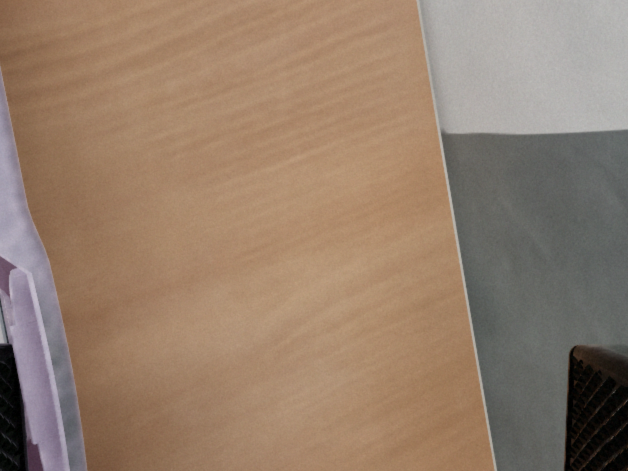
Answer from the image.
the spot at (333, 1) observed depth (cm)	23
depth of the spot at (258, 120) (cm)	22
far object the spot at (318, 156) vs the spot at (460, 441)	spot at (460, 441)
